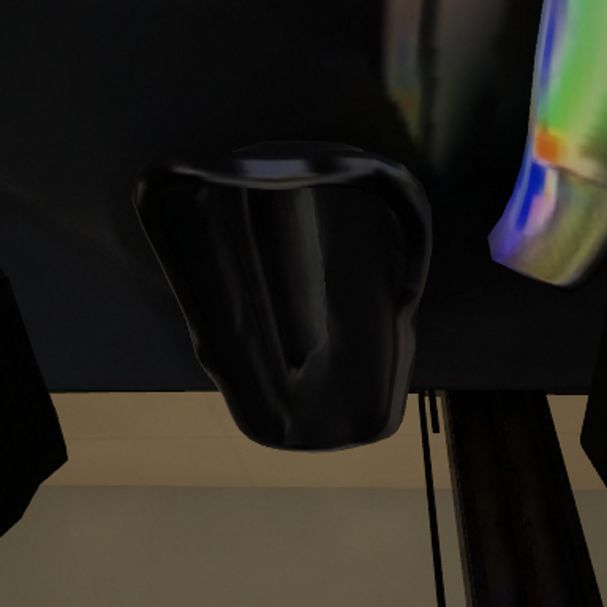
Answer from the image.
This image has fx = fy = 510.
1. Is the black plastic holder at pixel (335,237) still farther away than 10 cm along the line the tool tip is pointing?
no
